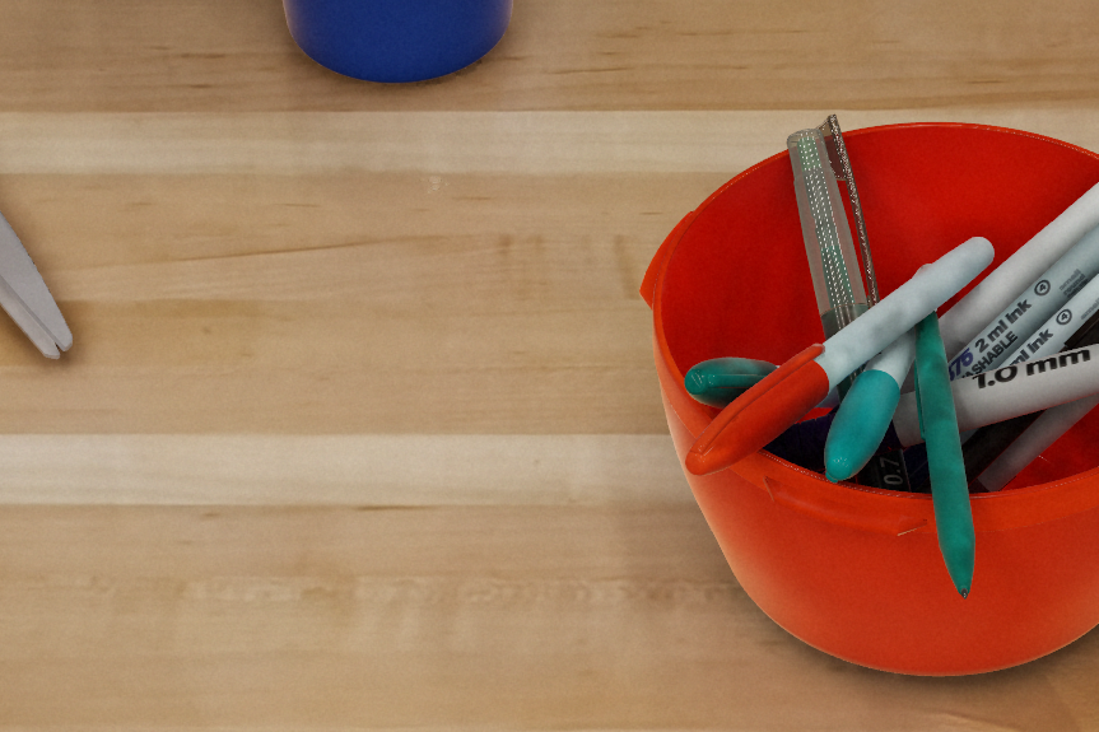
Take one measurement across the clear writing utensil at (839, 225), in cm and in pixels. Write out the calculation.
Physical size ≈ 1.6 cm
Edge pixels: (802, 233), (864, 220)
Size in pixels = √((864 - 802)² + (233 - 220)²) = 63 px
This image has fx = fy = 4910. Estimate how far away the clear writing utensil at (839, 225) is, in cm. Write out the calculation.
Depth = focal length × physical size / size in pixels = 4910 × 1.6 / 63 = 124.7 cm
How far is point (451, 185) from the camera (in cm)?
133.7
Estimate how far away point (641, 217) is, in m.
1.324
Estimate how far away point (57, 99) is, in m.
1.370
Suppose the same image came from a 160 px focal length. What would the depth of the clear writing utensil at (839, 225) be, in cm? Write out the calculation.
Depth = focal length × physical size / size in pixels = 160 × 1.6 / 63 = 4.1 cm
